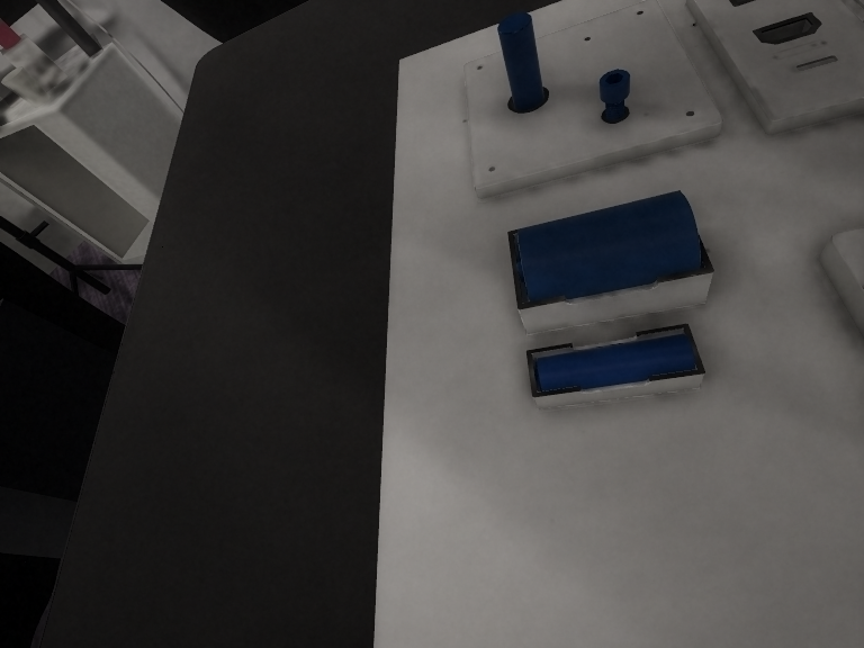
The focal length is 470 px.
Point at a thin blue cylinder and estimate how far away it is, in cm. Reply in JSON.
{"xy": [557, 375], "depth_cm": 16.1}
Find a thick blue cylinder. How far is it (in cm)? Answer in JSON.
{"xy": [604, 261], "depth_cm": 16.1}
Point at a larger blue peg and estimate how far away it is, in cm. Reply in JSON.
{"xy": [520, 75], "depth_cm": 23.1}
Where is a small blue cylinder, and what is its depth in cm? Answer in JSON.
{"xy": [612, 96], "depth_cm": 20.9}
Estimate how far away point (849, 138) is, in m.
0.185
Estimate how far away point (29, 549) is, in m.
0.436
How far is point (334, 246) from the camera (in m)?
0.267
